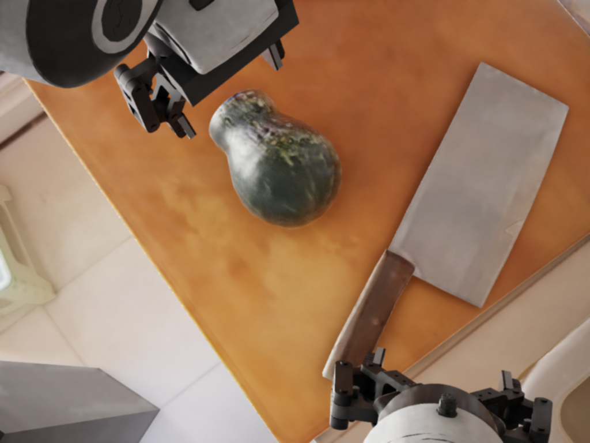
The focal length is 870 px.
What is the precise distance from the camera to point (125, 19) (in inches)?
17.79

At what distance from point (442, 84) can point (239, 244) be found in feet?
0.817

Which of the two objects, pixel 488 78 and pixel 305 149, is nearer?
pixel 305 149

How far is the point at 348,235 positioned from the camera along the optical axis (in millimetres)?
813

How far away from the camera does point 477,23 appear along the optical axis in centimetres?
84.8

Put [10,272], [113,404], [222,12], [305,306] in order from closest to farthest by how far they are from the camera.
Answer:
[222,12]
[305,306]
[113,404]
[10,272]

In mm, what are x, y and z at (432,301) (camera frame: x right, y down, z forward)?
(127, 74, 800)

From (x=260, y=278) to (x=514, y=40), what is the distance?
1.110 ft

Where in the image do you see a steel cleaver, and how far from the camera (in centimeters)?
(437,230), 80.1 centimeters

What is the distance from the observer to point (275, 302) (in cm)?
80.4

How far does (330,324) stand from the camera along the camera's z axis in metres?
0.799

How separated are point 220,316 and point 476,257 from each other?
0.797 ft

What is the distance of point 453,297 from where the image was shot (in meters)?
0.800

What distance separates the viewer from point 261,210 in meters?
0.752

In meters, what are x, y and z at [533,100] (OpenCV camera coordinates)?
(0.227, -0.115, 0.825)

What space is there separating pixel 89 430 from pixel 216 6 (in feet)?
2.526

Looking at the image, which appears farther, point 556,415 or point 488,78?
point 488,78

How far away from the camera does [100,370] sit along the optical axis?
160.9 cm

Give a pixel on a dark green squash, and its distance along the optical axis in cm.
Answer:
(296, 176), 73.0 cm
